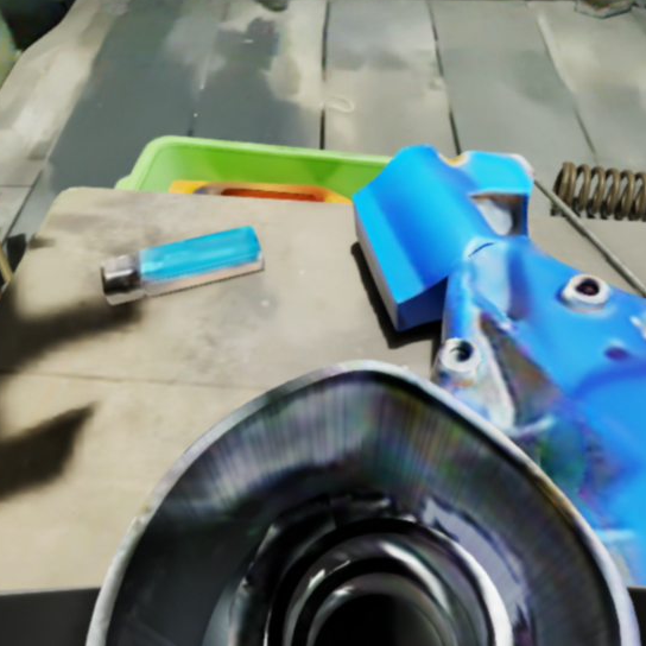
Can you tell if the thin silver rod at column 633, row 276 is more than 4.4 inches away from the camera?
Yes.
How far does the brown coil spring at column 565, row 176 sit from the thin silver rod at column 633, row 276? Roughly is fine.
Close to 15 inches.
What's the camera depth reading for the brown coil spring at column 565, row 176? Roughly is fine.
Maybe 23 inches.
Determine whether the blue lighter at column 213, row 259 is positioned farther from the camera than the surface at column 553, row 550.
Yes.
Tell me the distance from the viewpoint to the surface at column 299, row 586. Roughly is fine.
Roughly 3 inches from the viewpoint.
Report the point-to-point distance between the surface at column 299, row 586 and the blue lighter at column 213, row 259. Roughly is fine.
Close to 8 inches.
